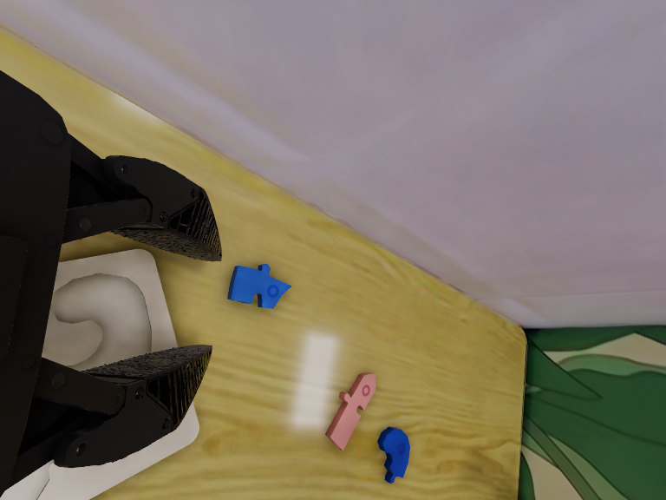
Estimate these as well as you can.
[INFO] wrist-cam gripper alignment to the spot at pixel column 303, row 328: 36mm to the right / 20mm down
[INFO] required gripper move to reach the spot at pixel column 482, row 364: 239mm to the right / 77mm down / 294mm forward
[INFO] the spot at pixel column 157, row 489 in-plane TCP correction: 39mm to the left / 112mm down
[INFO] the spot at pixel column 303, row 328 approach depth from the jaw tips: 93mm
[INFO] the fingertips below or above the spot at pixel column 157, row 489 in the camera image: above
